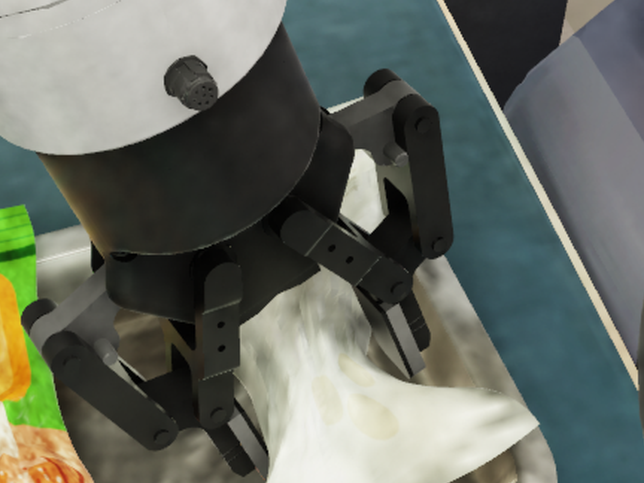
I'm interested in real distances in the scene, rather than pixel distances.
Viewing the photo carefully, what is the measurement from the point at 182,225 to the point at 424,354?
0.635 ft

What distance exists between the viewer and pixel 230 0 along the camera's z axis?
15.20 inches

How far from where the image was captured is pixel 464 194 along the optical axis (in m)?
0.659

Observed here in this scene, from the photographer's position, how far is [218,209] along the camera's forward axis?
0.423 m

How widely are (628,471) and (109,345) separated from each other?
20.7 cm

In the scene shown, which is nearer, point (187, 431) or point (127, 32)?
point (127, 32)

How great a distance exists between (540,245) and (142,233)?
252mm

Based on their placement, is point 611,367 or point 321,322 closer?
point 321,322

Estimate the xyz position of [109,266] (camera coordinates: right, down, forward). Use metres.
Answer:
(-0.060, 0.007, 0.454)

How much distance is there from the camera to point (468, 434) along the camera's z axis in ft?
1.692

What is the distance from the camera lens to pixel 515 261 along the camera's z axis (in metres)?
0.637

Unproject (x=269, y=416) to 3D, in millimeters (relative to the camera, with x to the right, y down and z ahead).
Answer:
(-17, 56, 517)

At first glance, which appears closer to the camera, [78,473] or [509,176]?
[78,473]

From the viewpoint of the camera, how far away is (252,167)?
42.1cm

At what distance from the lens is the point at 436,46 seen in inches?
28.17

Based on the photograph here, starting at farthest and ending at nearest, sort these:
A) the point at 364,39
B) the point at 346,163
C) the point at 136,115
the point at 364,39 > the point at 346,163 > the point at 136,115

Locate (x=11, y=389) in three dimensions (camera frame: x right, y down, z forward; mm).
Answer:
(-106, 51, 553)

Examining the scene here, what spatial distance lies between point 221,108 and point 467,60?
322 millimetres

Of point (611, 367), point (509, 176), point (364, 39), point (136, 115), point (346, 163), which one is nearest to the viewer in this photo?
point (136, 115)

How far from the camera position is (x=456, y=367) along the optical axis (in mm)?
582

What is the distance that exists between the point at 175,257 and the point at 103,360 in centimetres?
3.7

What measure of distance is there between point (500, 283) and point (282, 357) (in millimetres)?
133

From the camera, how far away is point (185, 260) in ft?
1.515
